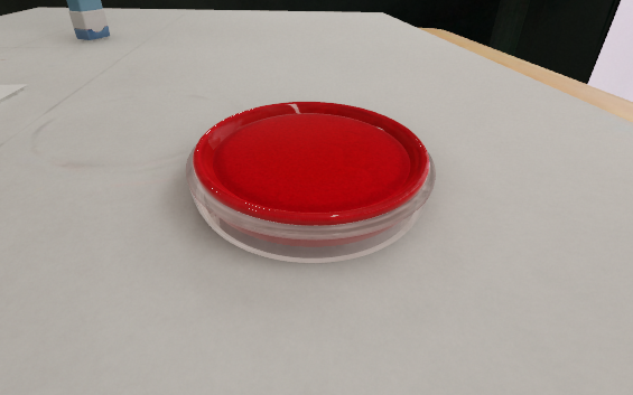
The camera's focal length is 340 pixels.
Input: How far away does the point at (x=447, y=172) sit from the point where this was shot?
Output: 131 mm.
Input: Is the distance from the camera to the point at (x=568, y=156) greater than the distance to the point at (x=35, y=264)? Reply YES or NO.
Output: YES.
Input: In this photo, does the point at (x=578, y=314) lie less than 200 mm from the point the shot was taken from? Reply YES or NO.
Output: YES.
Input: closer one? the point at (x=603, y=384) / the point at (x=287, y=22)
Output: The point at (x=603, y=384).
Input: depth of the point at (x=599, y=365)
Output: 76 mm.
